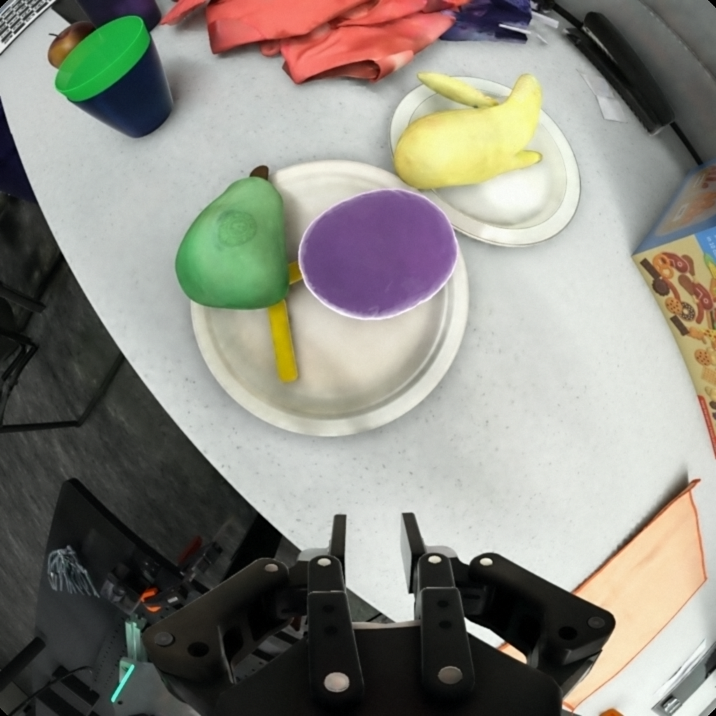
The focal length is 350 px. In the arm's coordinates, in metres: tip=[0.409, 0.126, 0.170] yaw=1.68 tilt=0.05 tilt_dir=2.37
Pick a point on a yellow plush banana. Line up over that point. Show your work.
Yellow plush banana: at (474, 131)
Spot straight below the gripper: (365, 482)
Gap right in the picture ≈ 0.061 m
Gap up in the picture ≈ 0.219 m
Picture right, in the arm's axes = (cos(yaw), sin(yaw)) = (cos(1.68), sin(1.68)) = (-0.109, 0.994)
Picture up, in the arm's axes = (-sin(yaw), cos(yaw)) = (-0.994, -0.109)
Move = gap right × picture right + gap up × picture up = 0.061 × (-0.109, 0.994) + 0.219 × (-0.994, -0.109) = (-0.224, 0.037) m
Goal = tip + move = (0.409, 0.126) + (-0.224, 0.037) = (0.185, 0.163) m
Distance to move = √((-0.224)² + 0.037²) = 0.227 m
Lined up already (within 0.02 m)? 0.227 ≥ 0.02, so no
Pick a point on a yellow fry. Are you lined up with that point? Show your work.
Yellow fry: at (286, 360)
Spot straight below the gripper: (365, 482)
Gap right in the picture ≈ -0.050 m
Gap up in the picture ≈ 0.083 m
Picture right, in the arm's axes = (cos(yaw), sin(yaw)) = (cos(1.68), sin(1.68)) = (-0.109, 0.994)
Picture up, in the arm's axes = (-sin(yaw), cos(yaw)) = (-0.994, -0.109)
Move = gap right × picture right + gap up × picture up = -0.050 × (-0.109, 0.994) + 0.083 × (-0.994, -0.109) = (-0.077, -0.059) m
Goal = tip + move = (0.409, 0.126) + (-0.077, -0.059) = (0.332, 0.067) m
Distance to move = √((-0.077)² + (-0.059)²) = 0.097 m
Lined up (within 0.02 m)? 0.097 ≥ 0.02, so no
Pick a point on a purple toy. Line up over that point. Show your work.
Purple toy: at (390, 241)
Spot straight below the gripper: (365, 482)
Gap right in the picture ≈ 0.007 m
Gap up in the picture ≈ 0.141 m
Picture right, in the arm's axes = (cos(yaw), sin(yaw)) = (cos(1.68), sin(1.68)) = (-0.109, 0.994)
Picture up, in the arm's axes = (-sin(yaw), cos(yaw)) = (-0.994, -0.109)
Move = gap right × picture right + gap up × picture up = 0.007 × (-0.109, 0.994) + 0.141 × (-0.994, -0.109) = (-0.141, -0.008) m
Goal = tip + move = (0.409, 0.126) + (-0.141, -0.008) = (0.268, 0.118) m
Distance to move = √((-0.141)² + (-0.008)²) = 0.141 m
Lined up already (within 0.02 m)? 0.141 ≥ 0.02, so no
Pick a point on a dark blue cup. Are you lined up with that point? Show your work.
Dark blue cup: at (149, 95)
Spot straight below the gripper: (365, 482)
Gap right in the picture ≈ -0.164 m
Gap up in the picture ≈ 0.284 m
Picture right, in the arm's axes = (cos(yaw), sin(yaw)) = (cos(1.68), sin(1.68)) = (-0.109, 0.994)
Picture up, in the arm's axes = (-sin(yaw), cos(yaw)) = (-0.994, -0.109)
Move = gap right × picture right + gap up × picture up = -0.164 × (-0.109, 0.994) + 0.284 × (-0.994, -0.109) = (-0.264, -0.194) m
Goal = tip + move = (0.409, 0.126) + (-0.264, -0.194) = (0.145, -0.068) m
Distance to move = √((-0.264)² + (-0.194)²) = 0.328 m
Lined up (within 0.02 m)? 0.328 ≥ 0.02, so no
